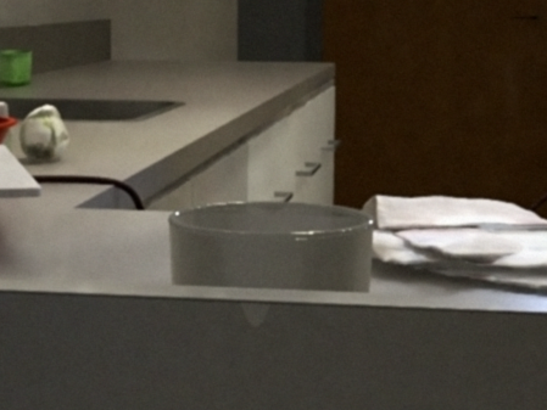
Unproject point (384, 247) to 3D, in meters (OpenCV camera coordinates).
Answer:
(0.077, 0.030, 1.013)

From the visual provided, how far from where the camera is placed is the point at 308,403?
1.573ft

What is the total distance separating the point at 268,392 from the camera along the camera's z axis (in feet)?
1.578

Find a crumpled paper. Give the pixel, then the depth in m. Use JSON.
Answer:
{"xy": [50, 128], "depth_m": 1.606}

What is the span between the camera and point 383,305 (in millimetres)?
452

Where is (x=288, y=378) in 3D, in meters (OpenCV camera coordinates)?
(0.005, 0.057, 0.479)

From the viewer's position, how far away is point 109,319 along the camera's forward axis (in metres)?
0.485

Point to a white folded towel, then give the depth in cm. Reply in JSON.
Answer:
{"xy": [409, 240], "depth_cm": 102.0}

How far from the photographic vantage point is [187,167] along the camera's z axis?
1818 millimetres

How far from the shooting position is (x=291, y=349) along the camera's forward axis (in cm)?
47.8

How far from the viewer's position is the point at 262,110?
2469mm

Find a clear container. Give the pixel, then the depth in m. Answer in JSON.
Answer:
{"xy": [331, 237], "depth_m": 0.478}

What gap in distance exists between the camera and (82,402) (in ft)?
1.611
